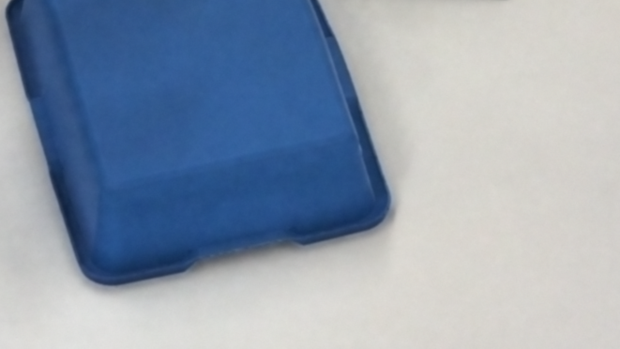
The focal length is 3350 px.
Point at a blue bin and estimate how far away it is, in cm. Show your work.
Position in the image: (120, 73)
Endpoints: (37, 130), (343, 54)
Span in the image = √((343 − 37)² + (130 − 54)²) = 315 px
Physical span ≈ 24.4 cm
Distance = focal length × physical span / span in the image = 3350 × 24.4 / 315 = 259.5 cm
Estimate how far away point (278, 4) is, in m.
2.55
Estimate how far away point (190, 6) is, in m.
2.55
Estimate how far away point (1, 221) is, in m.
2.50
